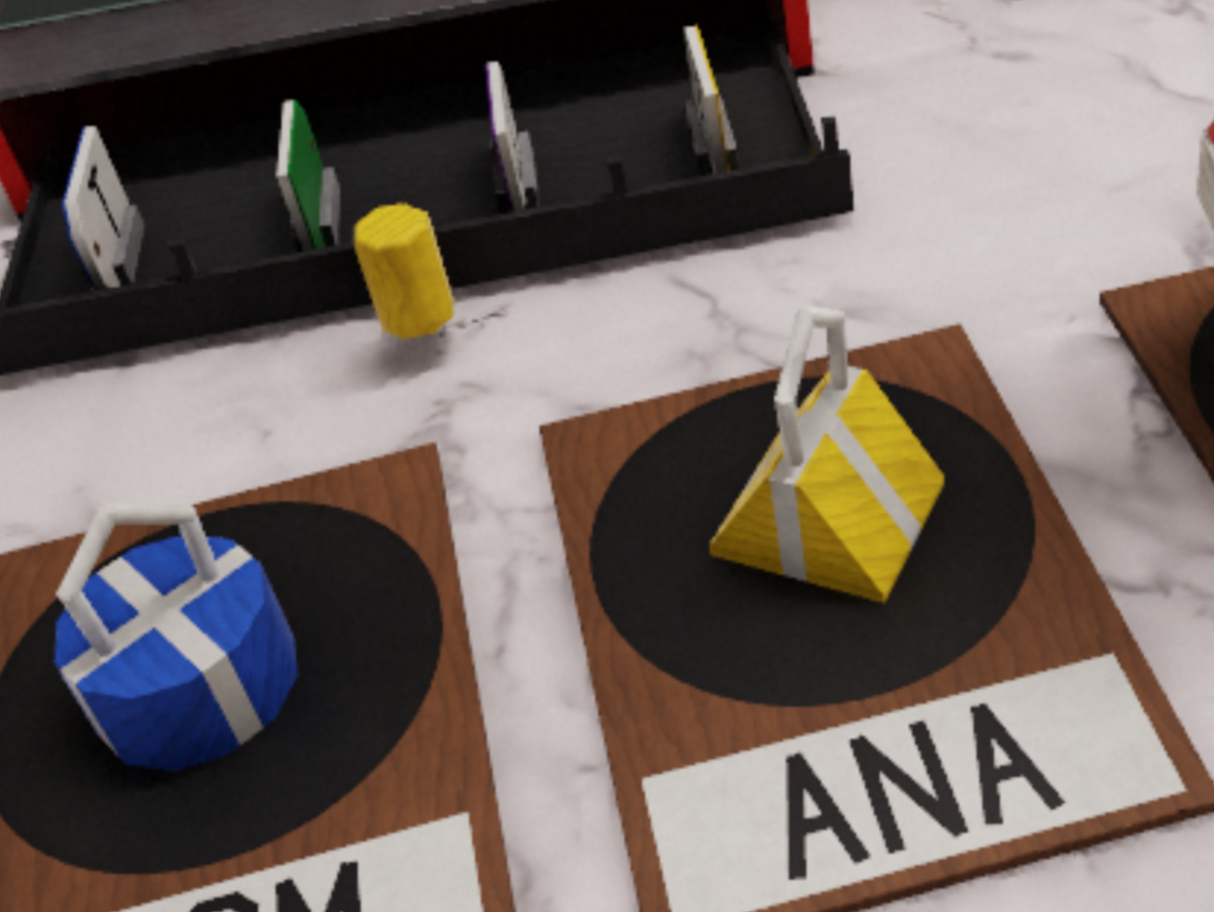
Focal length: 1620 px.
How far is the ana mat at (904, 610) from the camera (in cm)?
36.6
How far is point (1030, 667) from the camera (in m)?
0.348
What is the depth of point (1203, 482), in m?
0.389
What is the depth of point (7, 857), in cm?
34.1
